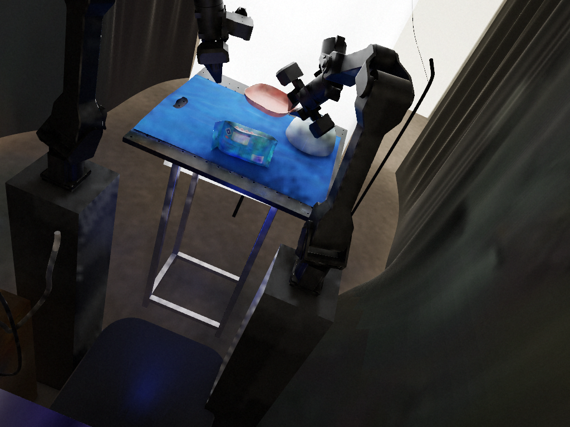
### Could you work out the distance between the pink dish at pixel (265, 102) and pixel (265, 301)? A rough figure will do.
0.58 m

### How far back from the lens is the pink dish at pixel (265, 102)? A rough figure will do.
1.13 m

### Order the blue packet at pixel (246, 150) and pixel (156, 281) by distance to the camera: which is closest?
The blue packet at pixel (246, 150)

